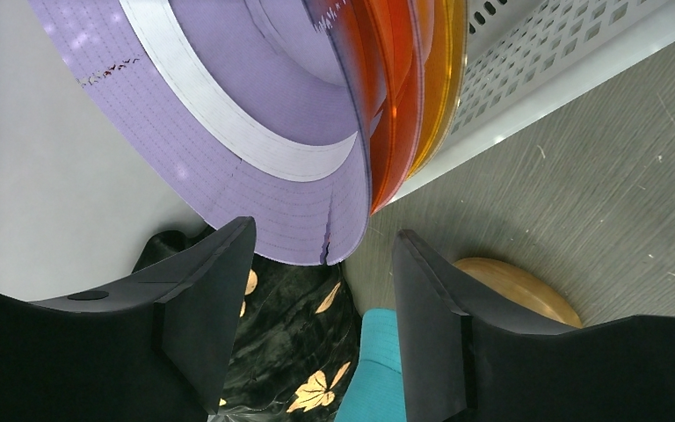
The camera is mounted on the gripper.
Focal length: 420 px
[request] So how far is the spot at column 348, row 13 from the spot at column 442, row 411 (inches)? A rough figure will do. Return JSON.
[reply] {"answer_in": 4}
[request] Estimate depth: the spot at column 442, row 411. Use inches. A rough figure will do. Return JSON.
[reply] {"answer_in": 3}
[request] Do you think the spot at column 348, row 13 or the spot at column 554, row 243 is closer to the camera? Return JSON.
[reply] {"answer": "spot at column 348, row 13"}
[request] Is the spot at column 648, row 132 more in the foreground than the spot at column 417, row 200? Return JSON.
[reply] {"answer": true}
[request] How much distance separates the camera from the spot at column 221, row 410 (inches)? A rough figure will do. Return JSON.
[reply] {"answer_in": 23}
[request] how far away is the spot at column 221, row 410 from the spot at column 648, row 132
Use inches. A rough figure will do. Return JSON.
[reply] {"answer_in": 23}
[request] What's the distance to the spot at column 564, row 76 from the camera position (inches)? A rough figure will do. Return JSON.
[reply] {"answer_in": 6}
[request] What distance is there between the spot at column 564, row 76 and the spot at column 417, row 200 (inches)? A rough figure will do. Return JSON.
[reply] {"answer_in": 11}
